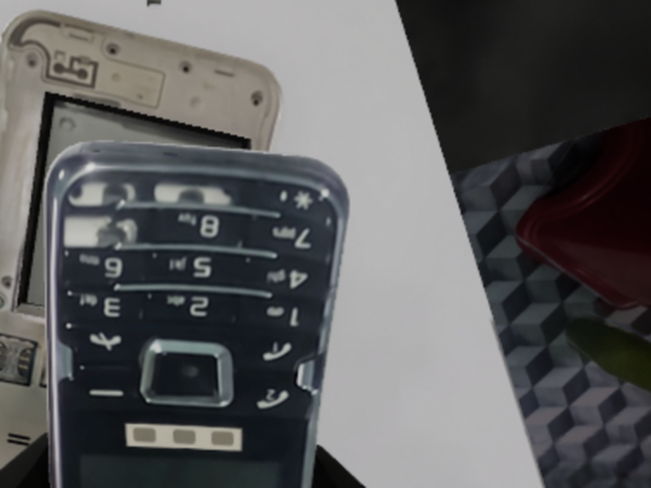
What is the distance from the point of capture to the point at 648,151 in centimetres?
94.2

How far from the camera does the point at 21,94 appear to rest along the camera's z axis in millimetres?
101

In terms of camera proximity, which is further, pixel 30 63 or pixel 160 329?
pixel 30 63

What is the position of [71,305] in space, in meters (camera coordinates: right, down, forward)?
(-0.044, 0.011, 0.072)

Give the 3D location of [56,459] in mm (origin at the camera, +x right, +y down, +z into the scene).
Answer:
(-52, 42, 79)

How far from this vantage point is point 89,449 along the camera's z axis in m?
0.08

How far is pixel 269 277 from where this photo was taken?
81mm

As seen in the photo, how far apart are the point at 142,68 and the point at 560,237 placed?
0.98 m

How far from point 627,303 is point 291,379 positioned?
3.847 feet

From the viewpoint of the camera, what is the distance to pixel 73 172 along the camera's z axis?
2.71 inches

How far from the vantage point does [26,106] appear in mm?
102

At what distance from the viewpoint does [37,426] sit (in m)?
0.12

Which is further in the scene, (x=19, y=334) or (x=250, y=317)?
(x=19, y=334)

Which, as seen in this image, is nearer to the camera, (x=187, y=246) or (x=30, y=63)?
(x=187, y=246)

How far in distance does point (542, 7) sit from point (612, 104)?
0.16 m

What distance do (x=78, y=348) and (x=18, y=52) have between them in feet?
0.25

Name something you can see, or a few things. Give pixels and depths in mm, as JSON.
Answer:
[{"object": "black keypad phone", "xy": [158, 428], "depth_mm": 83}]

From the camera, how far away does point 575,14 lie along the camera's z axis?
0.71 meters
